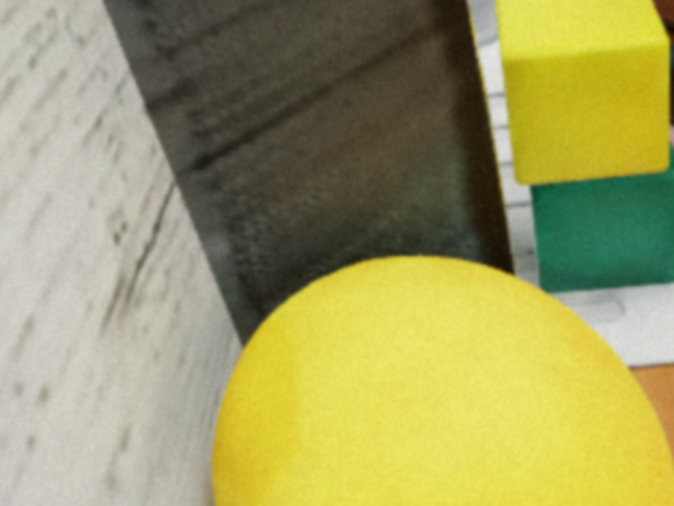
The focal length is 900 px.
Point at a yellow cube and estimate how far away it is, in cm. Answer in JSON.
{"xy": [593, 63], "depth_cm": 15.9}
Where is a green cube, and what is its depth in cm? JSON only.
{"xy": [580, 253], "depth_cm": 18.5}
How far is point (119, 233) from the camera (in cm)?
11.3
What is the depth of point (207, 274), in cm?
14.3
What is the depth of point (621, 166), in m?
0.17
